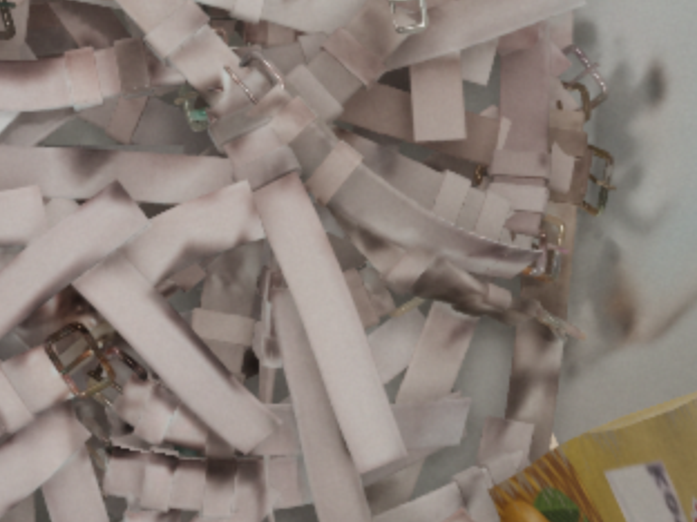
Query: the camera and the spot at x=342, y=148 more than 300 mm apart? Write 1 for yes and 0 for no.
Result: 1
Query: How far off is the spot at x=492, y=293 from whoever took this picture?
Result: approximately 757 mm
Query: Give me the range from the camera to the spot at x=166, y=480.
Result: approximately 729 mm
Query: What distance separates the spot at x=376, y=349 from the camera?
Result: approximately 787 mm
